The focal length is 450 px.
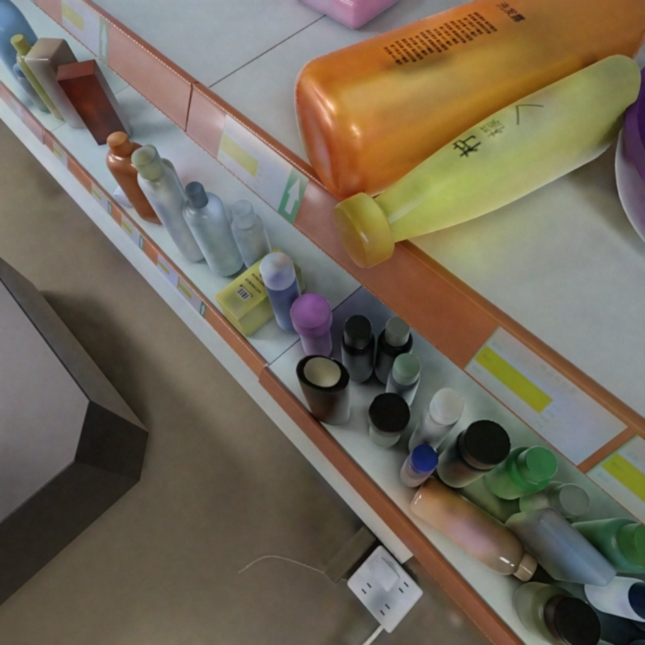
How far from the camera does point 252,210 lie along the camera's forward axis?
78.5 centimetres

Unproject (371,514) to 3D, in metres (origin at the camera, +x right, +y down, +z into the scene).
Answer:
(0.083, 0.327, 0.763)

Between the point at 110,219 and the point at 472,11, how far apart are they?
3.231 feet

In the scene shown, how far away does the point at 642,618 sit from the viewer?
0.52m

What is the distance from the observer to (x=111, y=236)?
1.09 m

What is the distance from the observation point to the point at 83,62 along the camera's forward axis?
3.256 feet

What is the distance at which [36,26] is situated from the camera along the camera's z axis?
4.568 ft

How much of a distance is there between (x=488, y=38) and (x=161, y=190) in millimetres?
624

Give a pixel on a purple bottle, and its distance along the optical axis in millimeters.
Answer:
[319,316], 697 millimeters

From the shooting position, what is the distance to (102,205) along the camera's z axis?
41.61 inches

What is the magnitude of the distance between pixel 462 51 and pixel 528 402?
20.0 cm

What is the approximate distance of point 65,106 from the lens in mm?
1098

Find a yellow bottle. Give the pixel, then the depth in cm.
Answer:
(523, 146), 23.9 cm

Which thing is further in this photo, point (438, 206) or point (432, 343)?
point (432, 343)

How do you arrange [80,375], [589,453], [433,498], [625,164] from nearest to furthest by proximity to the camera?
1. [589,453]
2. [625,164]
3. [433,498]
4. [80,375]

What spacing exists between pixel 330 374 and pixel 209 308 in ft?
1.24

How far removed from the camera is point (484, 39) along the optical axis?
0.838 ft

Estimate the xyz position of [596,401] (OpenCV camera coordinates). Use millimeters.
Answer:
(138, 40, 226)

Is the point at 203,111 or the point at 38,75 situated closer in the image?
the point at 203,111
